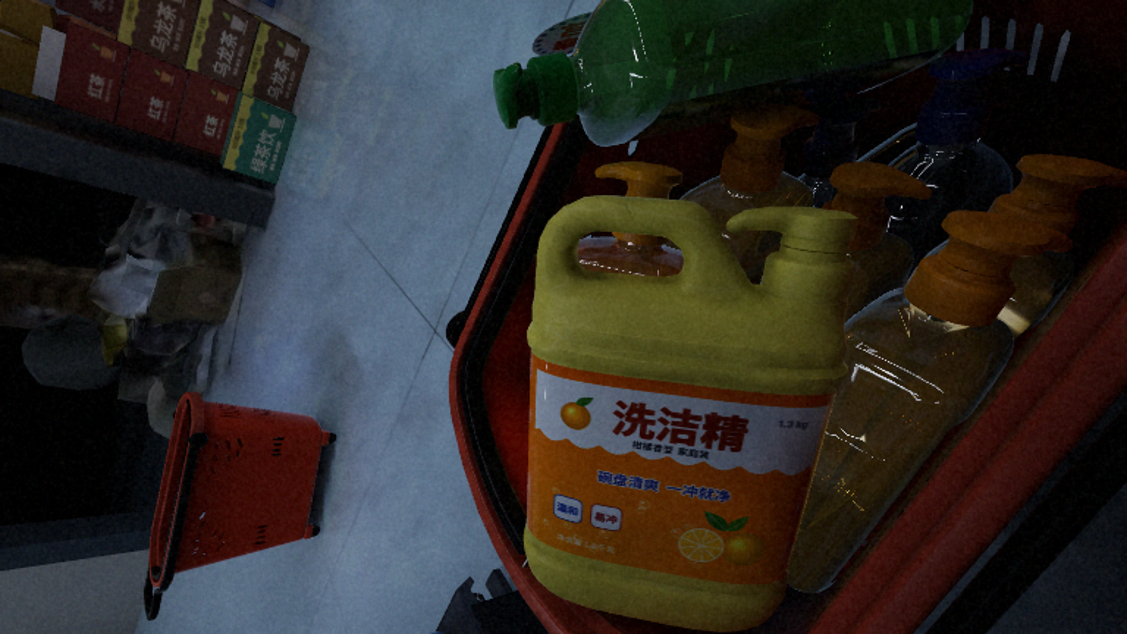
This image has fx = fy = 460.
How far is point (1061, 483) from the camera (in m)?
0.146
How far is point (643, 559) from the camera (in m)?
0.235
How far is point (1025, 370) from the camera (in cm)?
16.2
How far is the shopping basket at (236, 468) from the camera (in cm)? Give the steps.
Physical size ~ 45.6 cm
Edges: (157, 503), (318, 534)
Size in the image = sqrt((318 - 157)**2 + (534 - 503)**2) = 164 px
Distance = focal length * physical size / size in the image = 460 * 45.6 / 164 = 127.9 cm
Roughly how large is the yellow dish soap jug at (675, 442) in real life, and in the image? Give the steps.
Physical size ~ 21.1 cm
Edges: (653, 622), (705, 208)
Size in the image = sqrt((705 - 653)**2 + (622 - 208)**2) = 417 px
